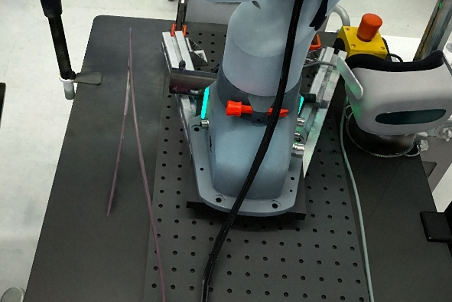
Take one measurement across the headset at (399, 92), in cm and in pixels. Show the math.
True size ≈ 11.7 cm
Edge pixels: (398, 62), (402, 134)
Size in the image = sqrt((402 - 398)^2 + (134 - 62)^2) = 72 px
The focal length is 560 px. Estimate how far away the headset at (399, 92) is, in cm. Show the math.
Depth = focal length * true size / size in the image = 560 * 11.7 / 72 = 91.0 cm
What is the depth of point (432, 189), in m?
1.611
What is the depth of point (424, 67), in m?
0.873
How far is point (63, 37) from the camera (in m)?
0.960
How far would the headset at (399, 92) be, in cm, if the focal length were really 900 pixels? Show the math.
Depth = focal length * true size / size in the image = 900 * 11.7 / 72 = 146.2 cm
